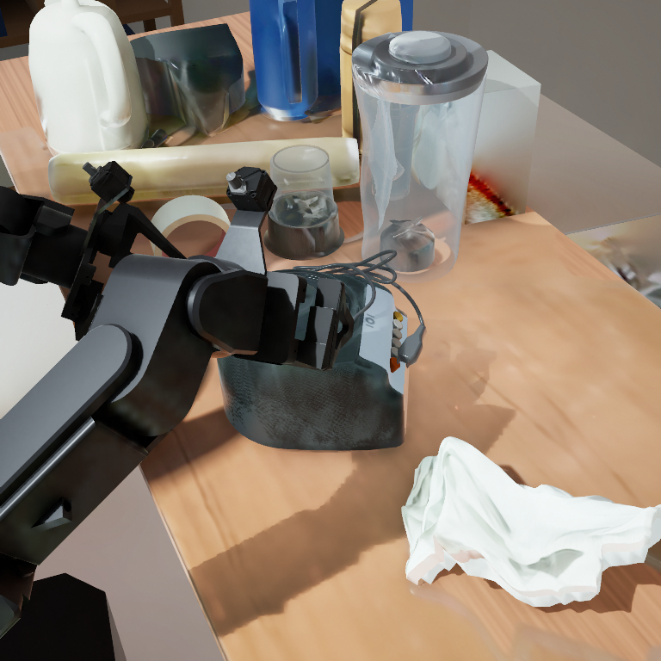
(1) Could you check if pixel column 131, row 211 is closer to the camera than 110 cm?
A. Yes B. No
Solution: A
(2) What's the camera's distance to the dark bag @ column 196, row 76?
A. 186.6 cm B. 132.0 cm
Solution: B
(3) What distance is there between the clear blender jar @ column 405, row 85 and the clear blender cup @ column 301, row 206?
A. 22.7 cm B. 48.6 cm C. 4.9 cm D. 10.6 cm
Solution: A
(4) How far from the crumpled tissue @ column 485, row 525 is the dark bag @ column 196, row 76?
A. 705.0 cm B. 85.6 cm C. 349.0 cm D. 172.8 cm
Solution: B
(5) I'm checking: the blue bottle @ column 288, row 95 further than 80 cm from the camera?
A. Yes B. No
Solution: A
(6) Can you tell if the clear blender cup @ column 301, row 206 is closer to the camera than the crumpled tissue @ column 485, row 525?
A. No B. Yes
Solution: A
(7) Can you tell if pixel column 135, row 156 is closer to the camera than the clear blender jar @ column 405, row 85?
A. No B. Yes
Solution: A
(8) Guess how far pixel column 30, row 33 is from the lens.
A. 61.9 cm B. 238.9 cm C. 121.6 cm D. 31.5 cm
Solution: C
